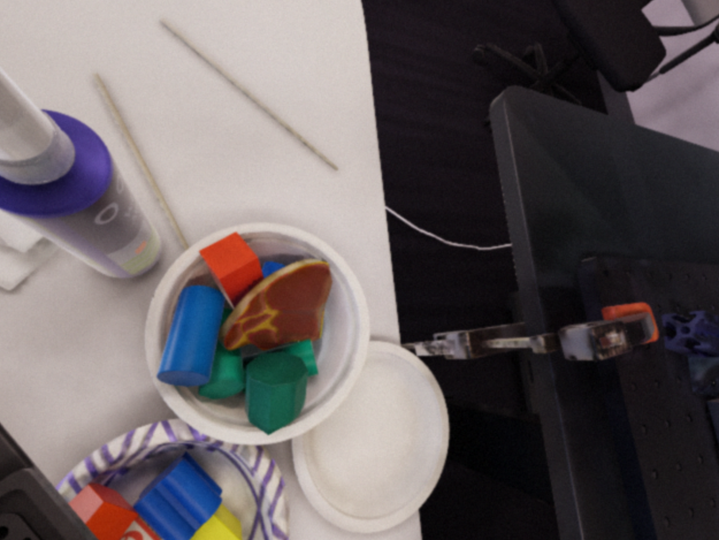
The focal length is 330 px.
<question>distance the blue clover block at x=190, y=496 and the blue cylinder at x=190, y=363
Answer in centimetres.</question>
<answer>9.4 centimeters</answer>
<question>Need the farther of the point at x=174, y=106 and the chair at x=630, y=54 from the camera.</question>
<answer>The chair at x=630, y=54</answer>
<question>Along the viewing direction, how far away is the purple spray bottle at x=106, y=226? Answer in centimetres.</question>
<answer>17.0 centimeters</answer>
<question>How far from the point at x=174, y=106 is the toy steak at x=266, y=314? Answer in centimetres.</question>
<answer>22.3 centimeters</answer>
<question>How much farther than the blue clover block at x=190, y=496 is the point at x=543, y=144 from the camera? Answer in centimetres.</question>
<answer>4.9 centimeters</answer>
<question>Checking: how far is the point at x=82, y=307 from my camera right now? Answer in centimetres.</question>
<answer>24.6 centimeters</answer>
